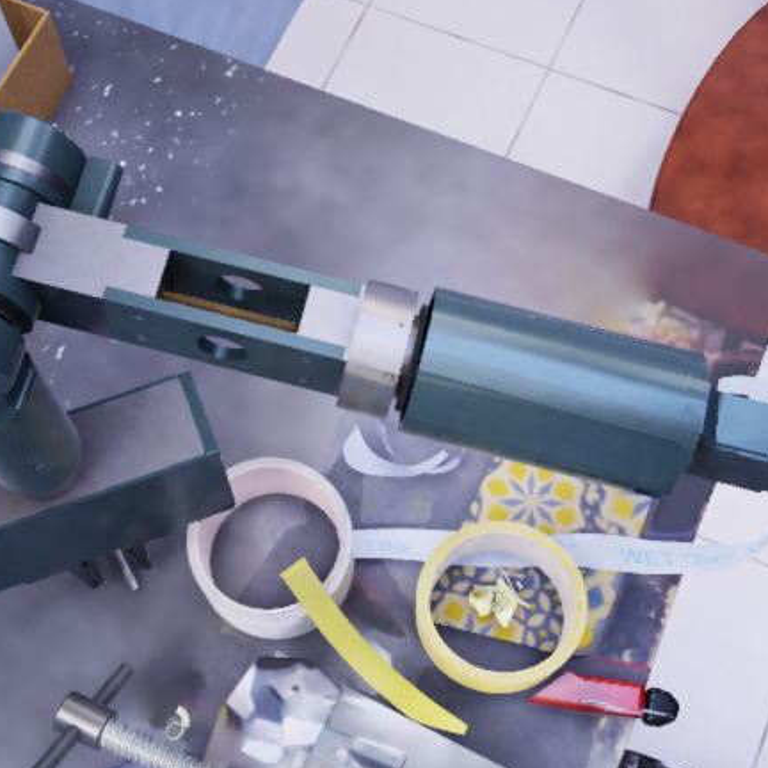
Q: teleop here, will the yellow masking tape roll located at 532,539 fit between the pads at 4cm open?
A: No.
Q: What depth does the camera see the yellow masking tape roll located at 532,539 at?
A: 63.8cm.
